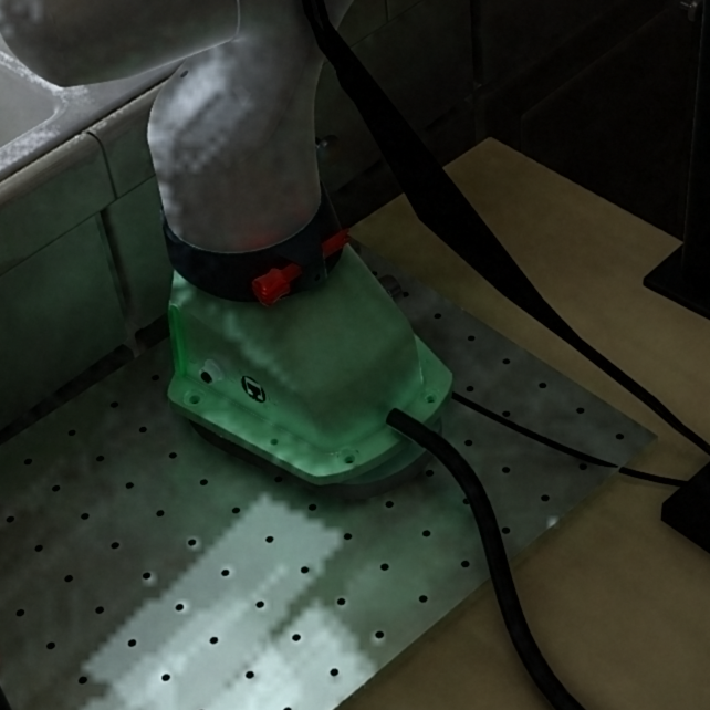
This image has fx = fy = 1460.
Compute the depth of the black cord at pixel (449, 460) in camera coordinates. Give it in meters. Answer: ~0.996 meters
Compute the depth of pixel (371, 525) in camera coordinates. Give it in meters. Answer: ~1.026 meters
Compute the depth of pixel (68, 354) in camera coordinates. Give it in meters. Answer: ~1.172 meters
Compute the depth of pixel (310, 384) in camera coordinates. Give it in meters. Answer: ~0.998 meters
